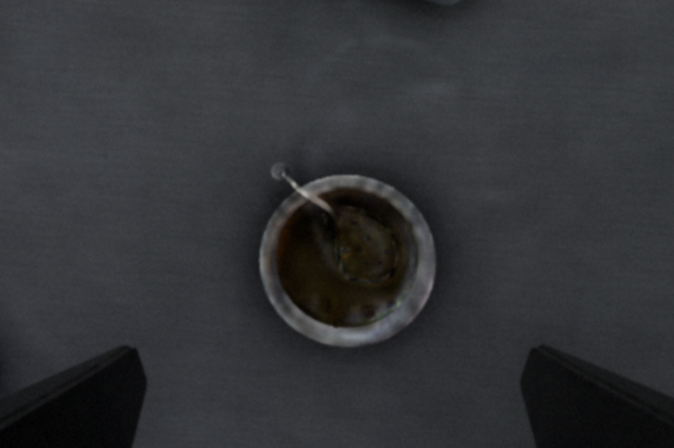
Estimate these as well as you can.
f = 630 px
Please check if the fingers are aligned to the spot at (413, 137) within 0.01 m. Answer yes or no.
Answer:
no
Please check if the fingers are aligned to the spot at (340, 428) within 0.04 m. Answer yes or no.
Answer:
no
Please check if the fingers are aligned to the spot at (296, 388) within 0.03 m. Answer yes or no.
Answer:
no
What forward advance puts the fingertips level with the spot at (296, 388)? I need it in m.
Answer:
0.033 m
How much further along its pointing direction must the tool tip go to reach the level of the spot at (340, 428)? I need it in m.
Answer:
0.027 m
